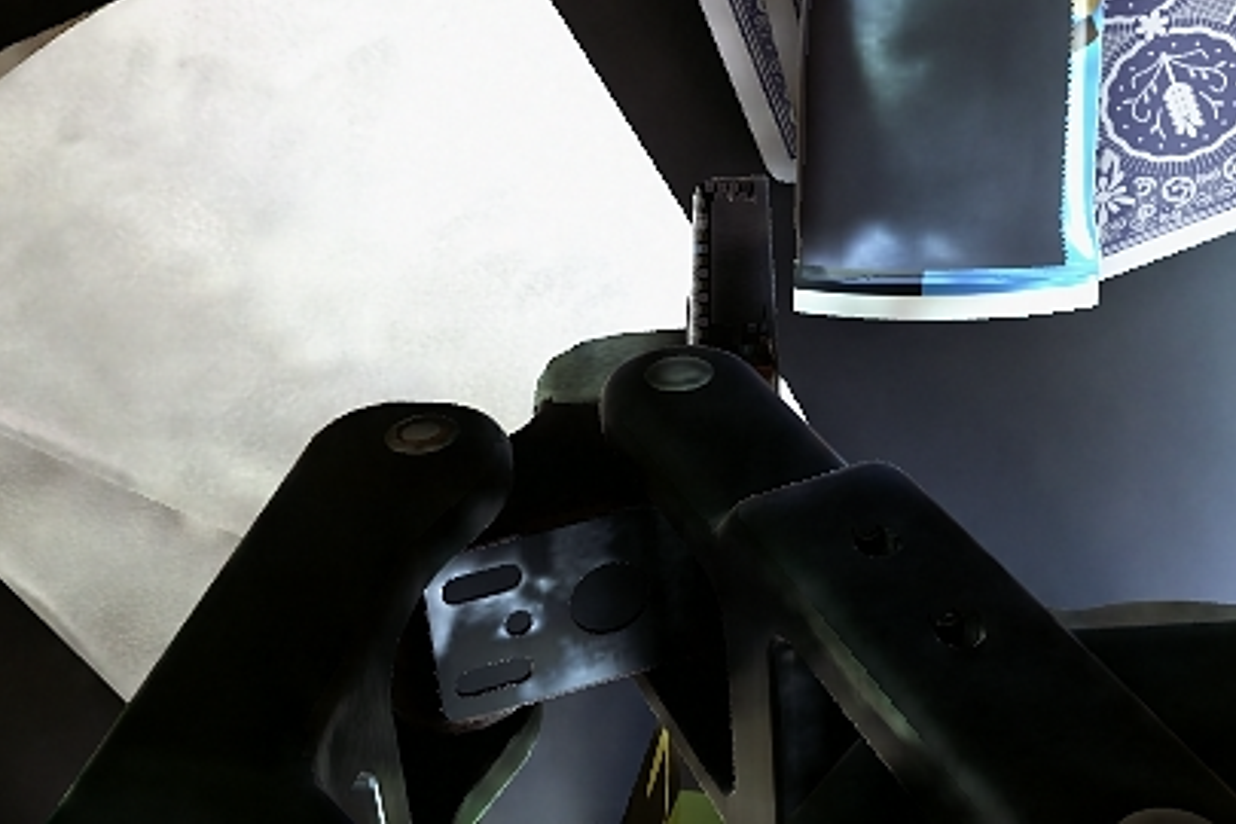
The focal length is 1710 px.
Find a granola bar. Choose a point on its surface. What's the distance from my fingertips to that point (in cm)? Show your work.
Where the fingertips would meet: pixel (1053, 230), depth ≈ 17.6 cm
Granola bar: pixel (959, 163), depth ≈ 26.7 cm
Ahead = object depth - fingertip depth = 26.7 - 17.6 = 9.1 cm
Right of the fingertips ≈ -0.3 cm
Down from the fingertips ≈ -1.3 cm
Straight-line distance = sqrt(ahead^2 + right^2 + down^2) = sqrt(9.1^2 + (-0.3)^2 + (-1.3)^2) = 9.2 cm
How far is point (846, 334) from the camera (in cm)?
31.8
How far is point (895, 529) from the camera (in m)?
0.100
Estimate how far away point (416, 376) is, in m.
0.311
